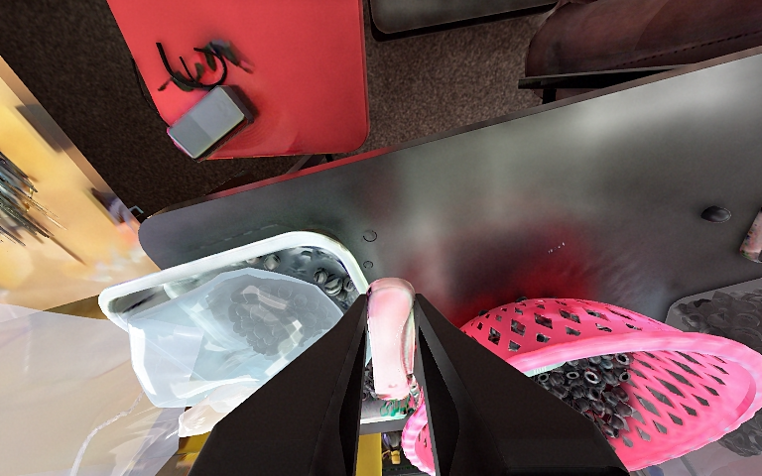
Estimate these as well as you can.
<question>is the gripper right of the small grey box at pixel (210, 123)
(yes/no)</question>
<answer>Yes.</answer>
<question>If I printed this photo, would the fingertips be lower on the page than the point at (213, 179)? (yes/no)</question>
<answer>Yes.</answer>
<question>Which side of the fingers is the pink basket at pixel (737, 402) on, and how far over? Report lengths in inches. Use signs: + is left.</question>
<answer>-12.1</answer>
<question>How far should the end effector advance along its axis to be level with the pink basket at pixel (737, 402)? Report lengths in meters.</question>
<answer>0.035</answer>
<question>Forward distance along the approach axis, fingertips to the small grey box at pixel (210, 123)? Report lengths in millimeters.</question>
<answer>338</answer>
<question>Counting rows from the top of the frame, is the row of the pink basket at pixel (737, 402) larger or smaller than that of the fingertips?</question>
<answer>Larger.</answer>
